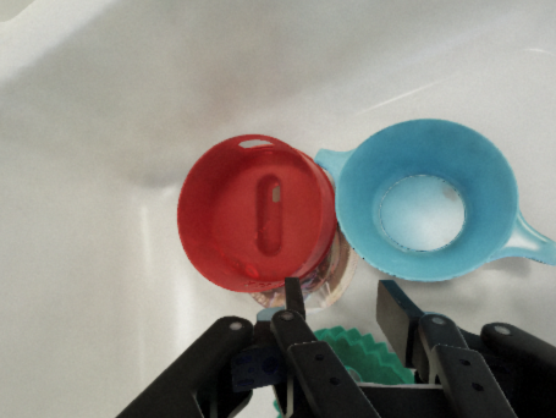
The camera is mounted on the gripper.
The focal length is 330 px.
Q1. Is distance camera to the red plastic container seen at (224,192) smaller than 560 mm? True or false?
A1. True

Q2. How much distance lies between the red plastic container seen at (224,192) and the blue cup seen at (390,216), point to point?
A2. 150 mm

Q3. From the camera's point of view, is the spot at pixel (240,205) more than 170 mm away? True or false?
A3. True

